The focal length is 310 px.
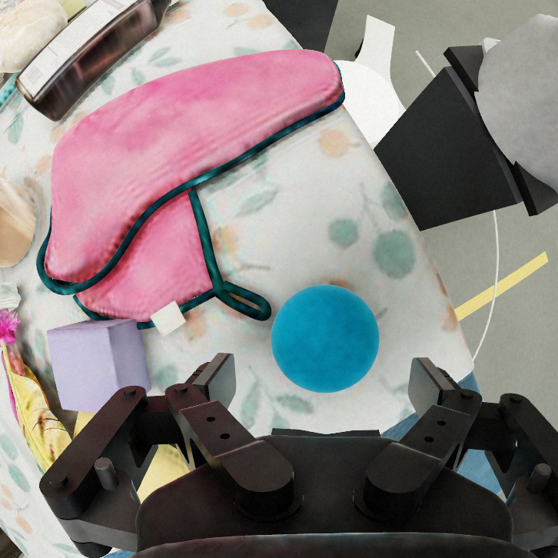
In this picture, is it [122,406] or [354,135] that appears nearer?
[122,406]

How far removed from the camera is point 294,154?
20.1 centimetres

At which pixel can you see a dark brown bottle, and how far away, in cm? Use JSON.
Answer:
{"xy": [61, 78], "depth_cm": 16.0}

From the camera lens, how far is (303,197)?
0.201 meters

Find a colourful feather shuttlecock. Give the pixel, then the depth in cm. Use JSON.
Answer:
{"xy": [48, 440], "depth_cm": 16.2}

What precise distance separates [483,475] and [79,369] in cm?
34.1

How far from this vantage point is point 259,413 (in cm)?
20.1

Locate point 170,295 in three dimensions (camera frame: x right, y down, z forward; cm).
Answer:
(-7.0, 1.0, 19.2)

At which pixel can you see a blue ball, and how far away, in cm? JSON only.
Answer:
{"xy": [340, 347], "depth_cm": 14.1}

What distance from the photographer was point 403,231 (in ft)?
0.665

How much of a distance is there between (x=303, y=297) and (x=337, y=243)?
2.38 inches

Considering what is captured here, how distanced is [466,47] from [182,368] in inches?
14.31

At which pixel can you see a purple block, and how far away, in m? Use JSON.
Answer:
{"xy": [84, 344], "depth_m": 0.152}

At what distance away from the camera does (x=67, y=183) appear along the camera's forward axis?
0.166 metres

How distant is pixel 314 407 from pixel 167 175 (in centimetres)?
18.1

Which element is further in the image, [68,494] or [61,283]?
[61,283]

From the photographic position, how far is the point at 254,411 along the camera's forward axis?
0.660 feet

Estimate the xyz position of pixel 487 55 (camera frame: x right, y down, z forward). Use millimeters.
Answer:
(180, -214, 187)

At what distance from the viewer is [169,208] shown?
0.625ft

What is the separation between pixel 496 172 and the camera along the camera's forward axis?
21.5 cm
